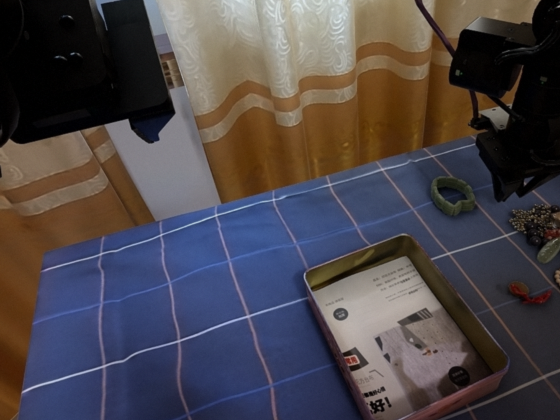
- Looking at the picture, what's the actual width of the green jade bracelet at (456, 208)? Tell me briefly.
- The green jade bracelet at (456, 208) is approximately 6.1 centimetres in width.
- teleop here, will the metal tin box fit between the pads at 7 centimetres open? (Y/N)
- N.
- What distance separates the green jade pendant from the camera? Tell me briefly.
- The distance from the camera to the green jade pendant is 55.1 centimetres.
